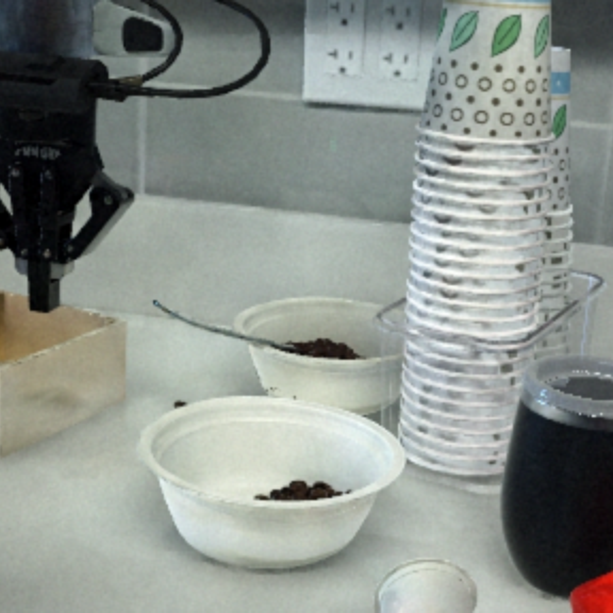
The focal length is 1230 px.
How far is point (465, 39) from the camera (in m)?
0.743
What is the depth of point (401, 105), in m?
1.022
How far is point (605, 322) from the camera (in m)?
1.028
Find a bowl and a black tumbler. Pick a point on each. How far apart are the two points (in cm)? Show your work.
Bowl: pixel (203, 475), depth ≈ 76.0 cm
Black tumbler: pixel (552, 475), depth ≈ 64.6 cm
Difference across the image ≈ 19.8 cm
Depth difference = 76.0 − 64.6 = 11.4 cm
Straight-line distance = √(difference across the image² + depth difference²) = √(19.8² + 11.4²) = 22.8 cm
